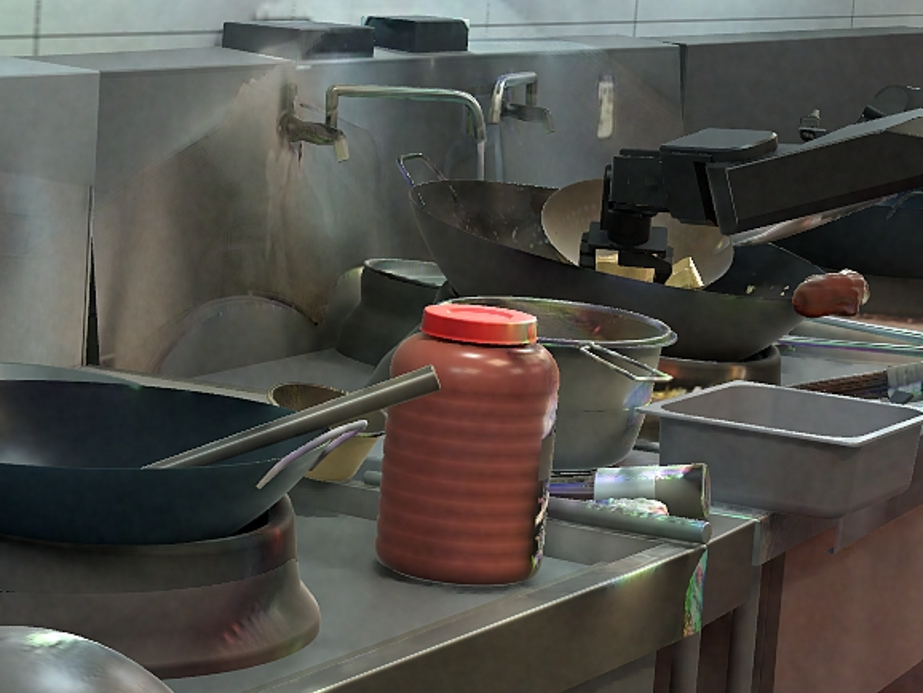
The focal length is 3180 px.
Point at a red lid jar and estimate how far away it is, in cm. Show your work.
Position in the image: (451, 475)
Edges: (456, 584), (477, 343)
Size in the image = sqrt((477 - 456)^2 + (584 - 343)^2) = 242 px
Physical size ≈ 24.9 cm
Depth = focal length * physical size / size in the image = 3180 * 24.9 / 242 = 327.2 cm
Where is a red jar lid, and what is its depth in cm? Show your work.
Position in the image: (441, 320)
Edges: (423, 317), (536, 330)
Size in the image = sqrt((536 - 423)^2 + (330 - 317)^2) = 114 px
Physical size ≈ 11.7 cm
Depth = focal length * physical size / size in the image = 3180 * 11.7 / 114 = 326.4 cm
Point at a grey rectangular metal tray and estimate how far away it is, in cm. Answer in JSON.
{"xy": [751, 459], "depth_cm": 356.9}
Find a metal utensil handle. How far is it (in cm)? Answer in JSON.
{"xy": [408, 384], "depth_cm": 299.7}
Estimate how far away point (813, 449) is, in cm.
353.2
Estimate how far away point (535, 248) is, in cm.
455.6
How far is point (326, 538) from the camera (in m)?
3.450
